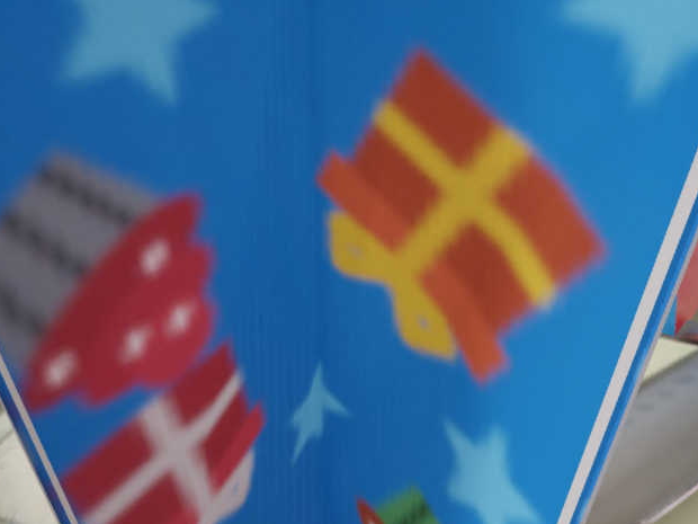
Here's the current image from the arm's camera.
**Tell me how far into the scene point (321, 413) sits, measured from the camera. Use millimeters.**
approximately 58 millimeters

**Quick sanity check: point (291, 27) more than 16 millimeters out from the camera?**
yep

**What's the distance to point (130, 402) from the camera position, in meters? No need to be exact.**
approximately 0.04 meters

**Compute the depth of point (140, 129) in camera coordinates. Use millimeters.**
approximately 31 millimeters

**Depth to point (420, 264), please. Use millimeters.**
approximately 42 millimeters

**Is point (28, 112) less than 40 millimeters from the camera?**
yep

